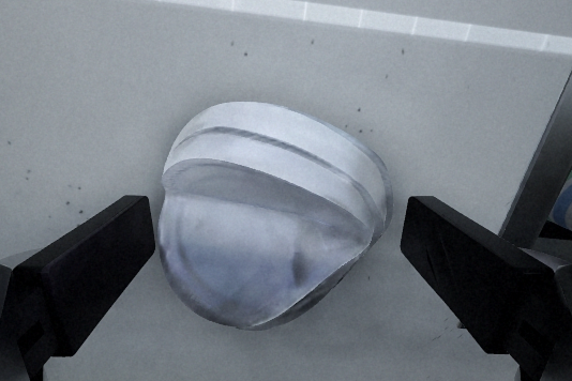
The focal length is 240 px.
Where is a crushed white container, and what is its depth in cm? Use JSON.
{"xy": [280, 263], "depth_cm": 9.3}
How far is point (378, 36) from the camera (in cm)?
8.7
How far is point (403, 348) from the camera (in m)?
0.131
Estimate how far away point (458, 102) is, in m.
0.094
